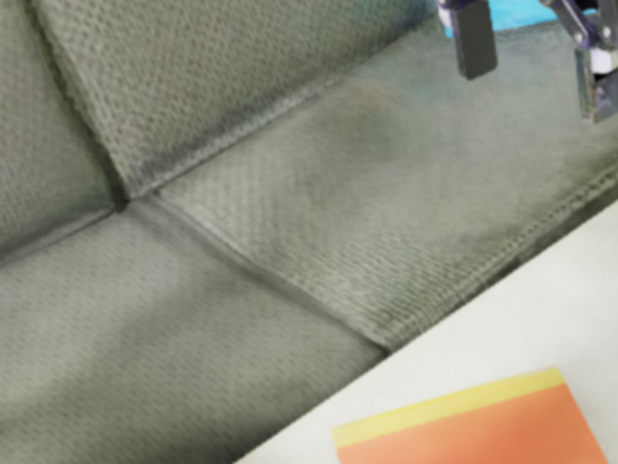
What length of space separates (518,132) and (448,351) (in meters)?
0.536

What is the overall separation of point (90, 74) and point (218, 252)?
298mm

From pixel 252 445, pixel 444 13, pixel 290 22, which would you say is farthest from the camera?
pixel 290 22

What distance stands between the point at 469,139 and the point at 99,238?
53.4 centimetres

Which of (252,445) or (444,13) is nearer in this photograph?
(444,13)

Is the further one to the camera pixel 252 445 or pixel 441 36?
pixel 441 36

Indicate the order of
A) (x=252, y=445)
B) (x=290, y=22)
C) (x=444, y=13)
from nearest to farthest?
(x=444, y=13) < (x=252, y=445) < (x=290, y=22)

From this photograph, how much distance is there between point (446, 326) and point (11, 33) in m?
0.695

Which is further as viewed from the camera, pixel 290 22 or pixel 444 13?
pixel 290 22

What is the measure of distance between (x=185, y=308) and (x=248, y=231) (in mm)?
190

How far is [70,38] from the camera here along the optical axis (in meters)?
1.913

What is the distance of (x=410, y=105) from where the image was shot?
6.800 ft

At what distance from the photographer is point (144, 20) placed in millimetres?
1968

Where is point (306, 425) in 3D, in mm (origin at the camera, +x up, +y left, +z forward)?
(-205, 3, 1487)

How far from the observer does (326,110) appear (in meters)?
2.113

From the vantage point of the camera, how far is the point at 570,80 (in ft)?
6.715

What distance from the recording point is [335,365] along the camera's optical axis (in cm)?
165.9

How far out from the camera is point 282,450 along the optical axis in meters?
1.463

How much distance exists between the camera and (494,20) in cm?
214.1

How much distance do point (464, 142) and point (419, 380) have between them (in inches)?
22.18

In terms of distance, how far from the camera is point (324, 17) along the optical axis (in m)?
2.140

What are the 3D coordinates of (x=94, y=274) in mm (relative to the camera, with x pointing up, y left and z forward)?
(-56, 280, 1866)

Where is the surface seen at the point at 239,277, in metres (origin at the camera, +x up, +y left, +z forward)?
(-0.060, 0.090, 1.850)
